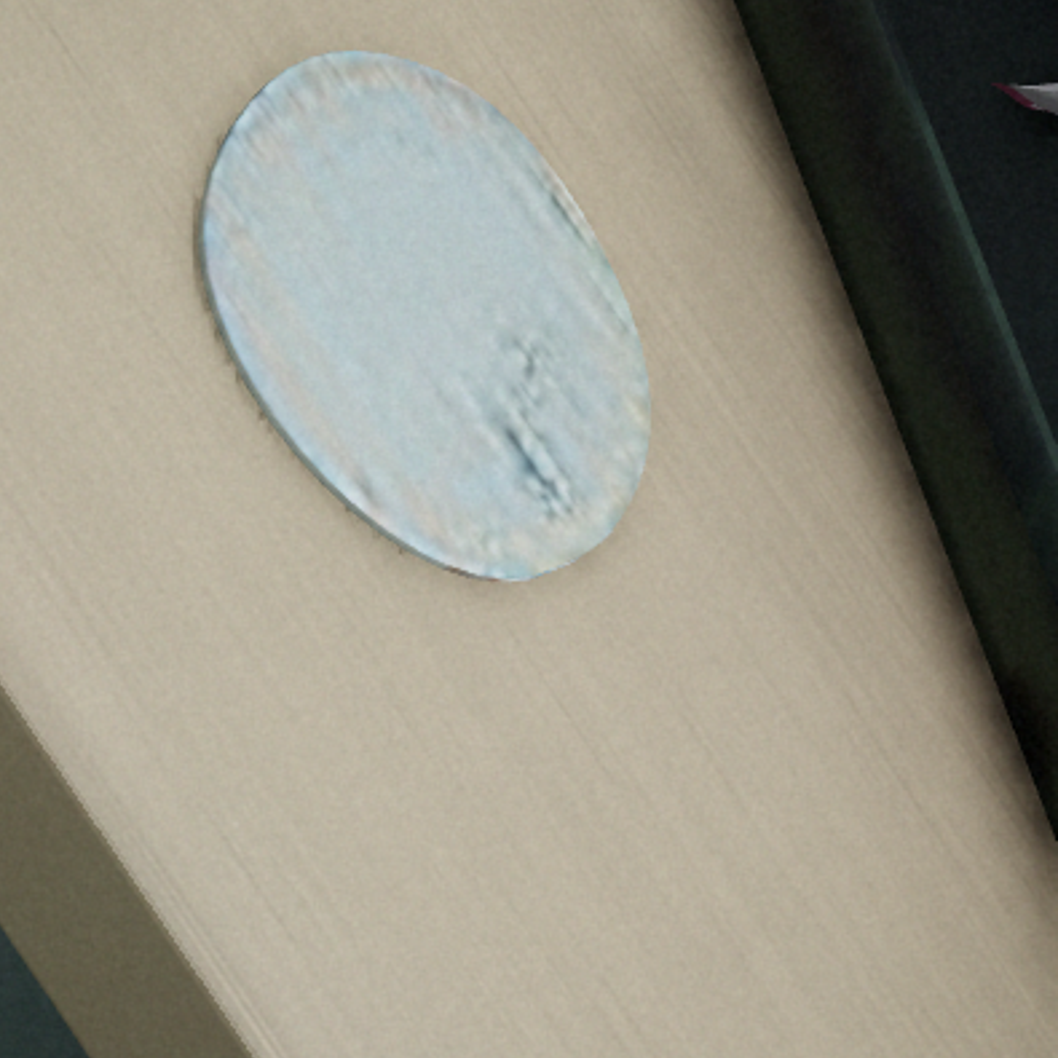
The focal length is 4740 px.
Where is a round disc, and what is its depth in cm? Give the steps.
Position in the image: (362, 215)
Opposite edges: (269, 83), (583, 554)
Size in the image = sqrt((583 - 269)**2 + (554 - 83)**2) = 566 px
True size ~ 7.4 cm
Depth = focal length * true size / size in the image = 4740 * 7.4 / 566 = 62.0 cm
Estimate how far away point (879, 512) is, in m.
0.672
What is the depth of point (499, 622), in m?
0.612
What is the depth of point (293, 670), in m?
0.584
